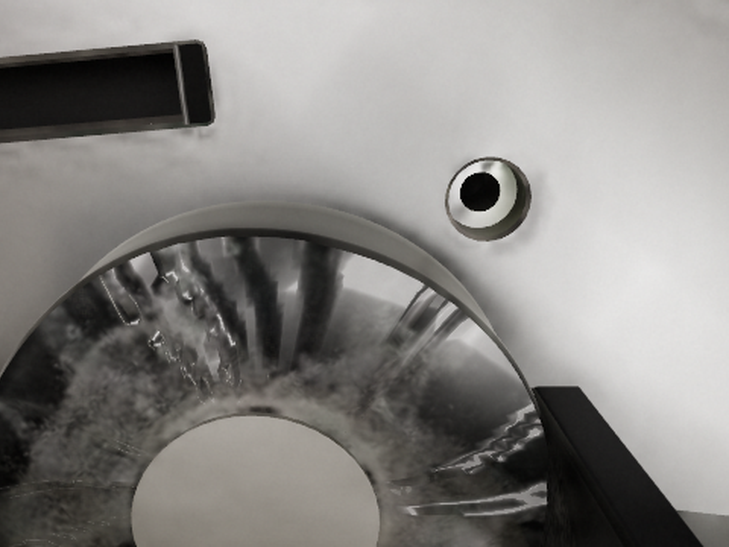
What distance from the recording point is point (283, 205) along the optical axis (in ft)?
0.29

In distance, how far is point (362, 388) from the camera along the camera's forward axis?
0.08 m

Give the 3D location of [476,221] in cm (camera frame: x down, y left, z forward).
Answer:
(-0.9, -1.8, 11.5)

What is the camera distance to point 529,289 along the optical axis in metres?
0.11

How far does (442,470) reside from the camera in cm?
8.4

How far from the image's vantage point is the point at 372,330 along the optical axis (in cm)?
7.9

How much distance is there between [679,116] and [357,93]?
0.05 meters

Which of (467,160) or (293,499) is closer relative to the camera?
(293,499)

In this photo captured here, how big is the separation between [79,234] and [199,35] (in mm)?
36

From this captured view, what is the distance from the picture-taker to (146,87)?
121 mm

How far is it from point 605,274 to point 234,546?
6.9 cm

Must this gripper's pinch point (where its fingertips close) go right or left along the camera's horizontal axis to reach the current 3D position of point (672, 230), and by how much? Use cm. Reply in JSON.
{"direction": "right", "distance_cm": 6.1}

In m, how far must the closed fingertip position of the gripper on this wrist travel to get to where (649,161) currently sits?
0.07

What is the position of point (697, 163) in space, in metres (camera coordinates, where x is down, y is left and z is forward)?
(-0.016, -0.050, 0.107)

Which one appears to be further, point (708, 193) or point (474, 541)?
point (708, 193)

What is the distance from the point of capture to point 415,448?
0.273ft

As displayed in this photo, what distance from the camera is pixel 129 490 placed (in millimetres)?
84

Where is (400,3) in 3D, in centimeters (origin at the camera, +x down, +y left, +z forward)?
(-3.8, -0.5, 9.9)

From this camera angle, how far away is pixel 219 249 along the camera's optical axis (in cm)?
7.5

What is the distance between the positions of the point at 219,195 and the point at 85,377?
1.50 inches

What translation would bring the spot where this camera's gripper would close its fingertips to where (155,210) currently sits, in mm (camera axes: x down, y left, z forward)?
(-31, 19, 2)

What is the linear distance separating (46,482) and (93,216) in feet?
0.14

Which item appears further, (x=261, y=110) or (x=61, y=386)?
(x=261, y=110)
